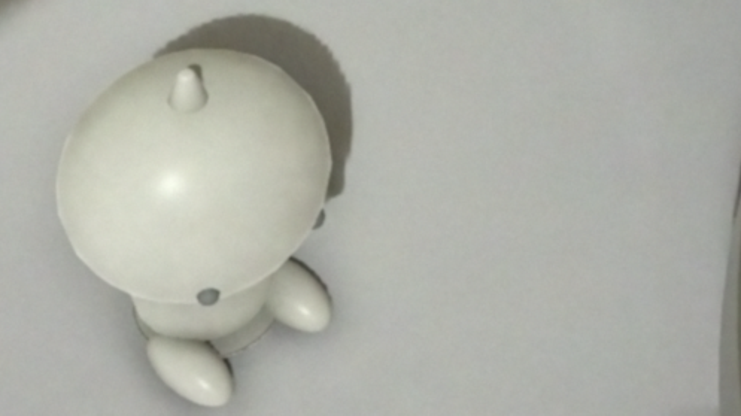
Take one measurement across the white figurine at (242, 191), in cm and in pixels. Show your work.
True span ≈ 4.6 cm
Edges: (109, 282), (326, 135)
Apparent span = √((326 - 109)² + (282 - 135)²) = 262 px
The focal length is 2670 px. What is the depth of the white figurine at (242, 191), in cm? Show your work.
Depth = focal length · true span / apparent span = 2670 · 4.6 / 262 = 46.9 cm
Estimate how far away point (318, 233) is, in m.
0.518
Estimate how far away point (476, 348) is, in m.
0.503
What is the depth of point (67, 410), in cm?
49.4
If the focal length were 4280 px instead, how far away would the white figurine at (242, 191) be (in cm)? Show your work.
Depth = focal length · true span / apparent span = 4280 · 4.6 / 262 = 75.1 cm
